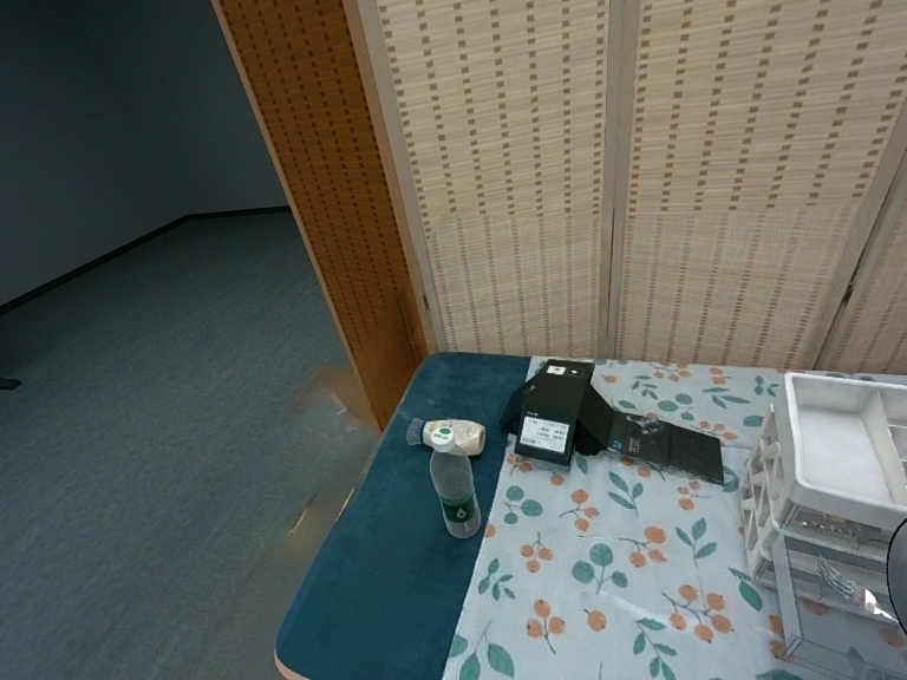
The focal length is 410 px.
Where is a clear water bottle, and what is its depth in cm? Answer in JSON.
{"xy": [455, 495], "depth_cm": 60.5}
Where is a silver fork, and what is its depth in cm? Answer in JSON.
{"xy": [857, 590], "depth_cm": 41.1}
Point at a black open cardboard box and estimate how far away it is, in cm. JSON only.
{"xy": [576, 419], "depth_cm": 72.7}
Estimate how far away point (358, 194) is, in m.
1.028
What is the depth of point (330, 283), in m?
1.364
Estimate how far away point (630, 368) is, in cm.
92.9
